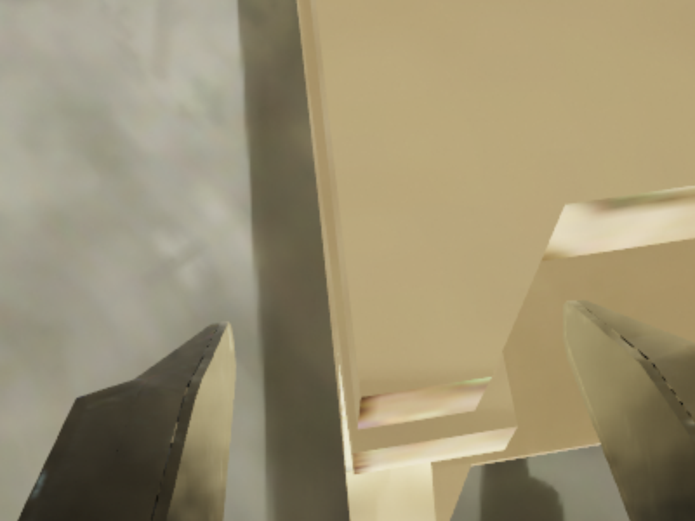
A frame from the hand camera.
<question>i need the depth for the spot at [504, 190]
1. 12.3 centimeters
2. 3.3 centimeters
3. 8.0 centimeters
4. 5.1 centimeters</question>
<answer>3</answer>
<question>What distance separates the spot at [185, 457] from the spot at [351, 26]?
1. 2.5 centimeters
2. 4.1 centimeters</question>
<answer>2</answer>
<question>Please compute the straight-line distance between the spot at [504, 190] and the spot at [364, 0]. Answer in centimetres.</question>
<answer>2.2 centimeters.</answer>
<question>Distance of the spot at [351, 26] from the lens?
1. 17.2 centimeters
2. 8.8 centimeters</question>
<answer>2</answer>
